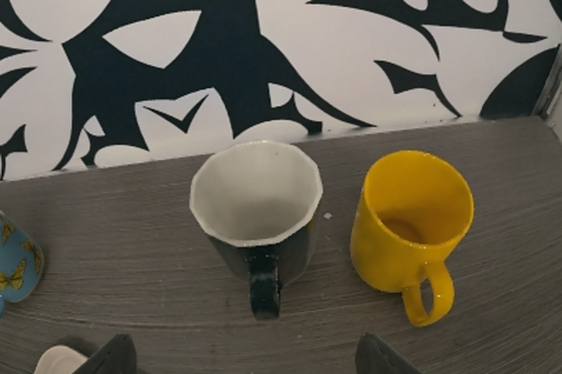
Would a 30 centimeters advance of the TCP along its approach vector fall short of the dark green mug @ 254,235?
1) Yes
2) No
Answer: 2) No
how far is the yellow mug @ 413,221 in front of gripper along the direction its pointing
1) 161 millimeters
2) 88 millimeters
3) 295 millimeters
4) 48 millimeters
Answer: 1) 161 millimeters
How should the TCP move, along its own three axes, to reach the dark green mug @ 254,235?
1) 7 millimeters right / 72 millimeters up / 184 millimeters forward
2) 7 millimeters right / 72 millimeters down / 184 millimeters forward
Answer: 2) 7 millimeters right / 72 millimeters down / 184 millimeters forward
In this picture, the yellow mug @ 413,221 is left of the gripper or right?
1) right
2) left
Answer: 1) right
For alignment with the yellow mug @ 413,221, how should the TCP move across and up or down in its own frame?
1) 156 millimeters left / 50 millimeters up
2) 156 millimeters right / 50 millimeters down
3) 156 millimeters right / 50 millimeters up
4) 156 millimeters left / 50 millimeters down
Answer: 2) 156 millimeters right / 50 millimeters down
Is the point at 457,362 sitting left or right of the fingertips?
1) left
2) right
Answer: 2) right
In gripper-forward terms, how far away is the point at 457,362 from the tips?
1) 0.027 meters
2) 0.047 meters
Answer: 2) 0.047 meters
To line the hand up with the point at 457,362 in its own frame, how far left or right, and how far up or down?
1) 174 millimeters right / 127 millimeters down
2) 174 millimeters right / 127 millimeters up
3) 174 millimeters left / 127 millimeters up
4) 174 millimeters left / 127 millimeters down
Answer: 1) 174 millimeters right / 127 millimeters down
